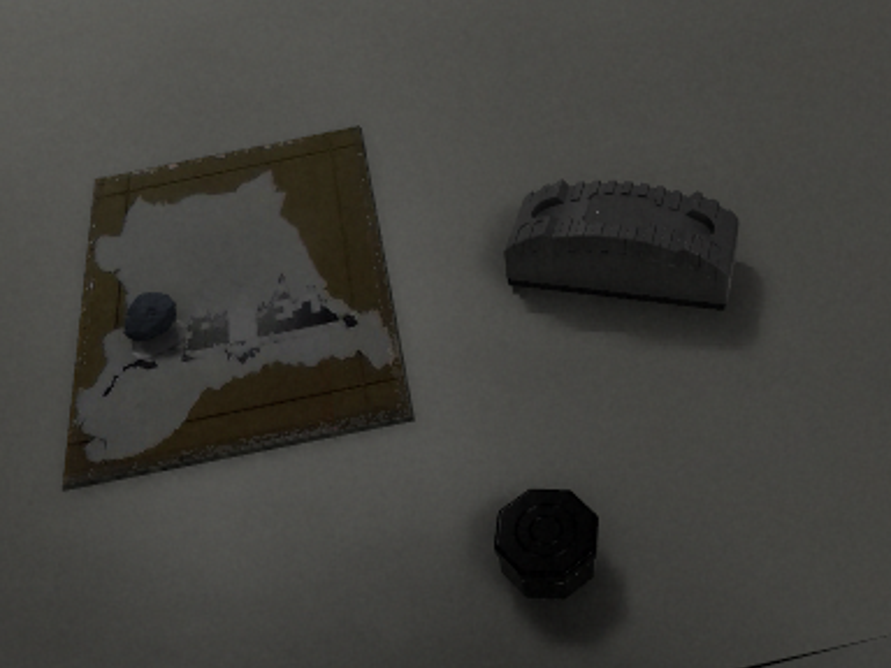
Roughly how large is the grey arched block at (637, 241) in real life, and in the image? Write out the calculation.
Actual size ≈ 13.6 cm
Edges: (513, 226), (735, 253)
Size in pixels = √((735 − 513)² + (253 − 226)²) = 224 px
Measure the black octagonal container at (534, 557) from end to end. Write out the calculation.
Actual size ≈ 5.5 cm
Edges: (546, 489), (546, 598)
Size in pixels = 598 − 489 = 109 px
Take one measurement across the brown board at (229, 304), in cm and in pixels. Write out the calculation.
Actual size ≈ 20.7 cm
Edges: (79, 334), (387, 273)
Size in pixels = √((387 − 79)² + (334 − 273)²) = 314 px
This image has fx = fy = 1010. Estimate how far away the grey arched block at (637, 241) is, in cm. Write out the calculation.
Depth = focal length × actual size / size in pixels = 1010 × 13.6 / 224 = 61.3 cm
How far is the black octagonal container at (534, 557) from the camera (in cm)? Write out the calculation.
Depth = focal length × actual size / size in pixels = 1010 × 5.5 / 109 = 51.0 cm
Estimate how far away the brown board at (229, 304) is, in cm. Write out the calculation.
Depth = focal length × actual size / size in pixels = 1010 × 20.7 / 314 = 66.6 cm
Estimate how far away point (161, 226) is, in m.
0.728
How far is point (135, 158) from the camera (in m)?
0.791
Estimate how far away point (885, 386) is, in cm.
57.0
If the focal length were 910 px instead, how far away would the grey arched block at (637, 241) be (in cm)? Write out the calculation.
Depth = focal length × actual size / size in pixels = 910 × 13.6 / 224 = 55.2 cm
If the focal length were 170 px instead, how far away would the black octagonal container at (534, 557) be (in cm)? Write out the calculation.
Depth = focal length × actual size / size in pixels = 170 × 5.5 / 109 = 8.6 cm
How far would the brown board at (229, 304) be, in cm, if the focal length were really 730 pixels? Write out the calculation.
Depth = focal length × actual size / size in pixels = 730 × 20.7 / 314 = 48.1 cm
